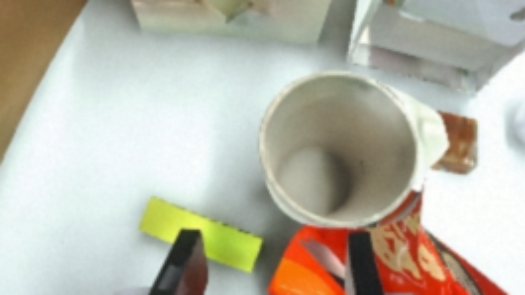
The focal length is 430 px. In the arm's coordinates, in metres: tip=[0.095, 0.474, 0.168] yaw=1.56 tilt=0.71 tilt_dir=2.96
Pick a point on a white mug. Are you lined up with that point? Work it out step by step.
White mug: at (315, 165)
Where the gripper would land if lowered straight down: (259, 256)
Offset right in the image ~ 0.038 m
Offset up in the image ~ 0.066 m
Image right, in the arm's axes = (cos(yaw), sin(yaw)) = (cos(1.56), sin(1.56)) = (0.011, 1.000)
Image up, in the arm's axes = (-sin(yaw), cos(yaw)) = (-1.000, 0.011)
Move = offset right * image right + offset up * image up = 0.038 * (0.011, 1.000) + 0.066 * (-1.000, 0.011) = (-0.066, 0.039) m
Goal = tip + move = (0.095, 0.474) + (-0.066, 0.039) = (0.029, 0.513) m
Distance to move = sqrt((-0.066)**2 + 0.039**2) = 0.077 m
Lined up (within 0.02 m)? 0.077 >= 0.02, so no
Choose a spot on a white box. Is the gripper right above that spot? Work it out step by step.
White box: at (474, 8)
Where the gripper would land if lowered straight down: (259, 256)
Offset right in the image ~ 0.117 m
Offset up in the image ~ 0.136 m
Image right, in the arm's axes = (cos(yaw), sin(yaw)) = (cos(1.56), sin(1.56)) = (0.011, 1.000)
Image up, in the arm's axes = (-sin(yaw), cos(yaw)) = (-1.000, 0.011)
Move = offset right * image right + offset up * image up = 0.117 * (0.011, 1.000) + 0.136 * (-1.000, 0.011) = (-0.135, 0.118) m
Goal = tip + move = (0.095, 0.474) + (-0.135, 0.118) = (-0.040, 0.592) m
Distance to move = sqrt((-0.135)**2 + 0.118**2) = 0.179 m
Lined up (within 0.02 m)? 0.179 >= 0.02, so no
